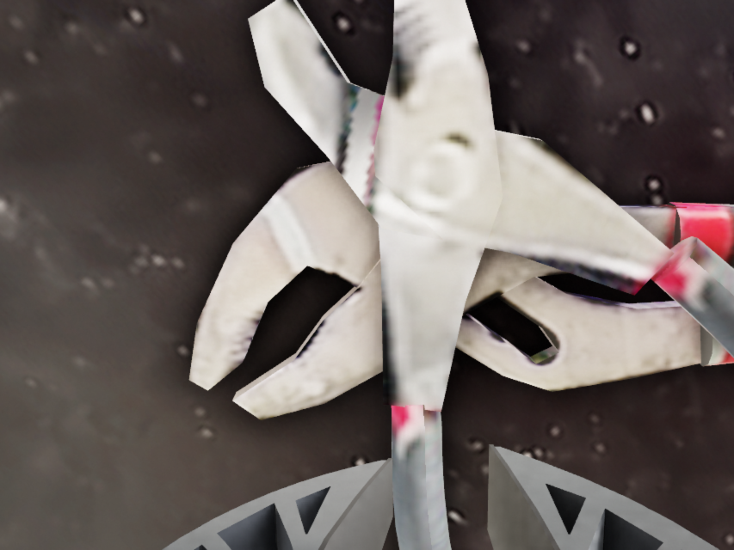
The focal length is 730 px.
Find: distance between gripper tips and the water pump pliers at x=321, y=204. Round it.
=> 0.06 m
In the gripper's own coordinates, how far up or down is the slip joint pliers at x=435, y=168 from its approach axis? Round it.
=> up by 0.05 m
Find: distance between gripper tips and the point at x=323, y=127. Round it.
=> 0.07 m
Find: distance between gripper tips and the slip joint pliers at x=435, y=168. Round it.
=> 0.06 m
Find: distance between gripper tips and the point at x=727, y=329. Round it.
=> 0.06 m
